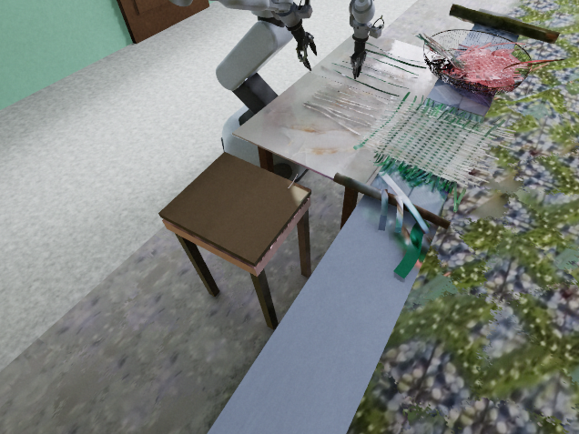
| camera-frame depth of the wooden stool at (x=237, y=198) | 4.2ft |
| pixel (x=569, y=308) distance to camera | 5.0ft |
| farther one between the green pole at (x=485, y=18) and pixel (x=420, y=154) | the green pole at (x=485, y=18) |
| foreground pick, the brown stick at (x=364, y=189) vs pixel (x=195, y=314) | the brown stick at (x=364, y=189) |
